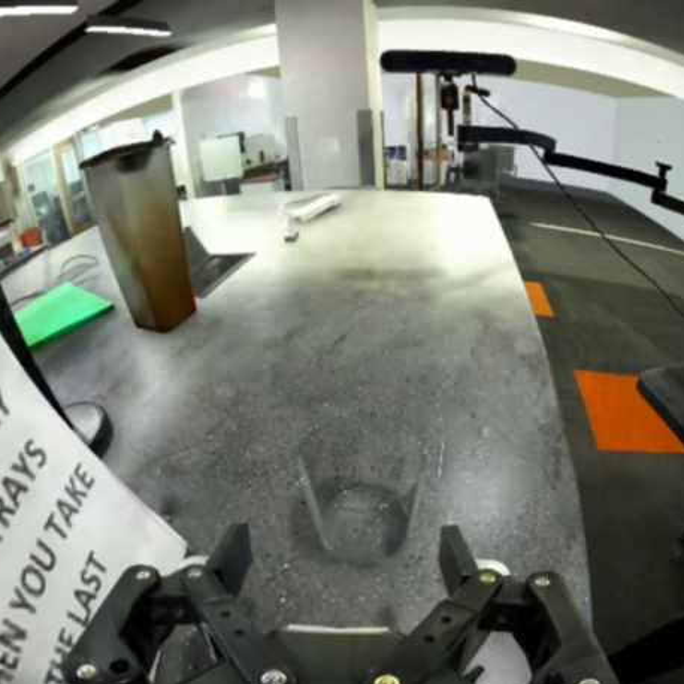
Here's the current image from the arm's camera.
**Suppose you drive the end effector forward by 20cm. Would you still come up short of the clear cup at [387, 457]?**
nope

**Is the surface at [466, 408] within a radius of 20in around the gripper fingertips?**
yep

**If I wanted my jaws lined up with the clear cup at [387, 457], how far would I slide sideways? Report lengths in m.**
Estimate: 0.029m to the right.

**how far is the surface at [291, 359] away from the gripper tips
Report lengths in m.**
About 0.326m straight-line.

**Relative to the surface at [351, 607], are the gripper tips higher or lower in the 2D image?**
In the 2D image, the gripper tips appear higher than the surface at [351, 607].

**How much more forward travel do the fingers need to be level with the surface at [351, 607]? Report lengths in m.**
Roughly 0.050m ahead of the tips.

